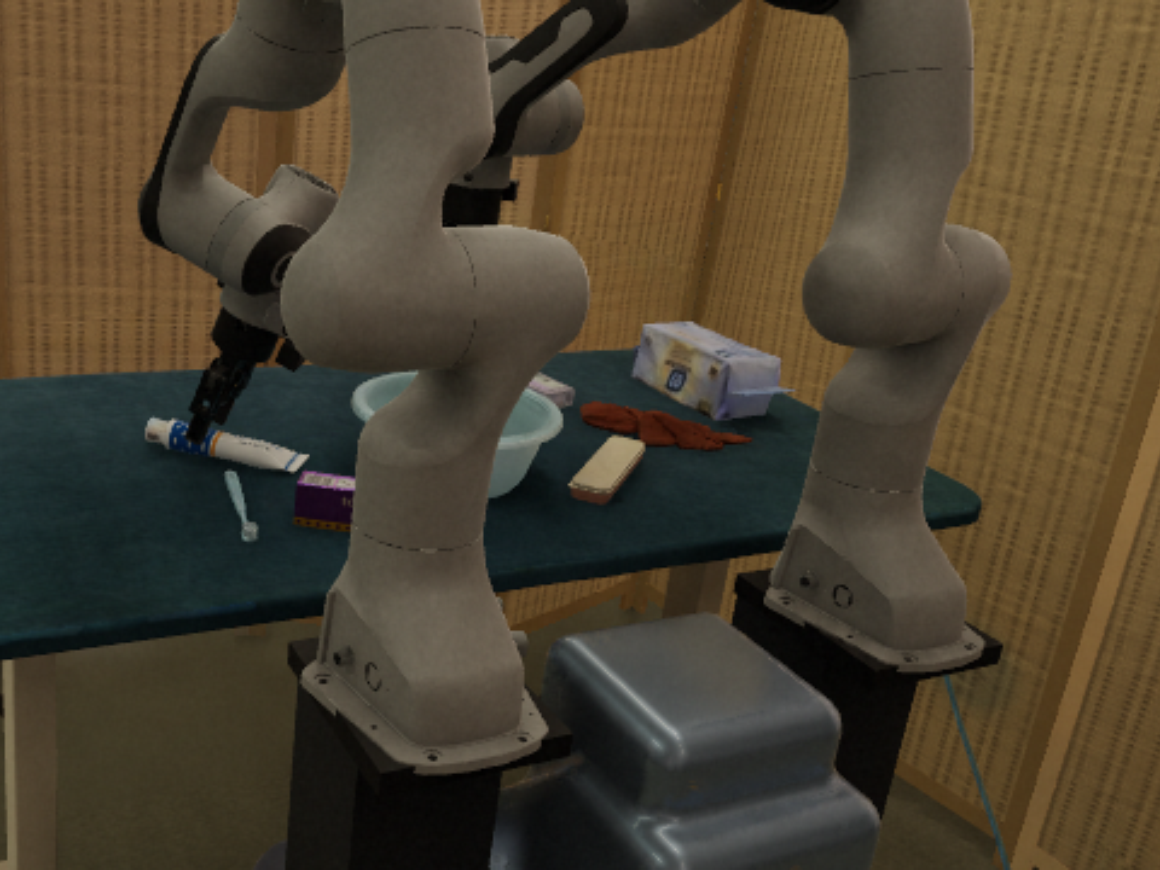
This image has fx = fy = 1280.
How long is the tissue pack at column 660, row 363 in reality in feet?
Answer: Roughly 0.7 ft.
